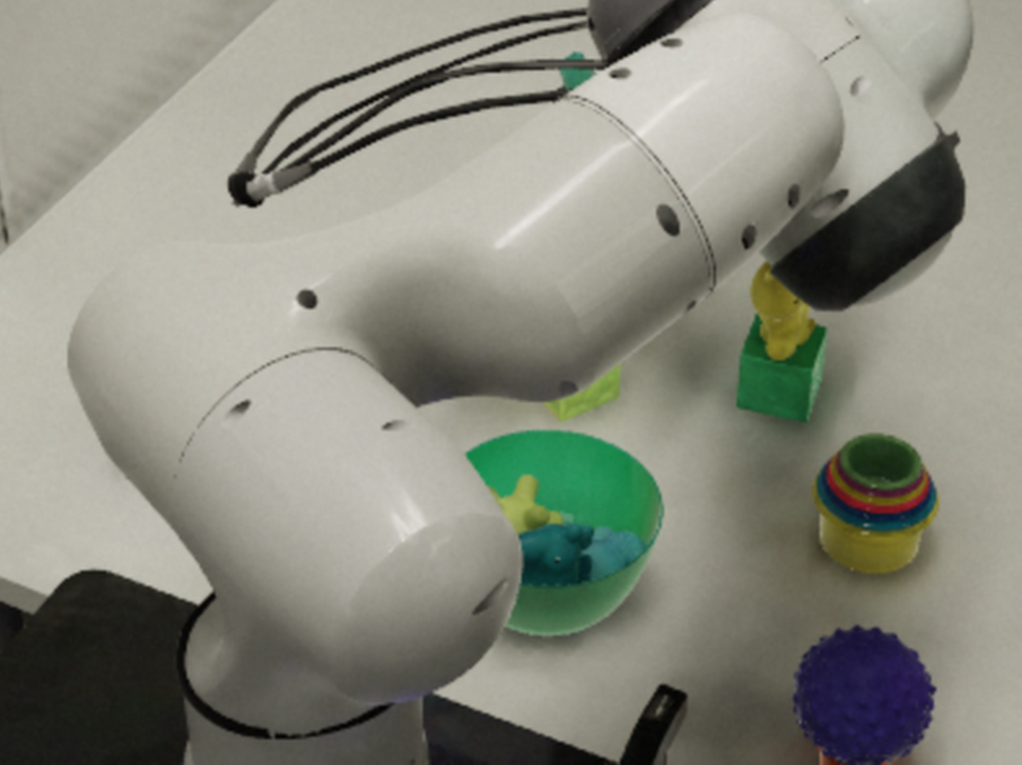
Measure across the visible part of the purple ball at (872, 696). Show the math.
True size ≈ 8.2 cm
Endpoints: (793, 689), (933, 702)
Apparent size = sqrt((933 - 793)^2 + (702 - 689)^2) = 141 px
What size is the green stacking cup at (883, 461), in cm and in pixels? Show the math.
True size ≈ 5.5 cm
Endpoints: (840, 461), (920, 461)
Apparent size = 920 - 840 = 80 px
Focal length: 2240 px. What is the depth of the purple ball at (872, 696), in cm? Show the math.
Depth = focal length * true size / apparent size = 2240 * 8.2 / 141 = 130.3 cm
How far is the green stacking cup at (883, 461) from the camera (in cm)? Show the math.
Depth = focal length * true size / apparent size = 2240 * 5.5 / 80 = 154.0 cm
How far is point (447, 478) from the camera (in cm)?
87.9
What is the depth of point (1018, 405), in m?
1.679
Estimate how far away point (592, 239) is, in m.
0.939
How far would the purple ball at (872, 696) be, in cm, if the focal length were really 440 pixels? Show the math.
Depth = focal length * true size / apparent size = 440 * 8.2 / 141 = 25.6 cm
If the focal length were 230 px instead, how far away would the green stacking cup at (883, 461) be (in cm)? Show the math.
Depth = focal length * true size / apparent size = 230 * 5.5 / 80 = 15.8 cm
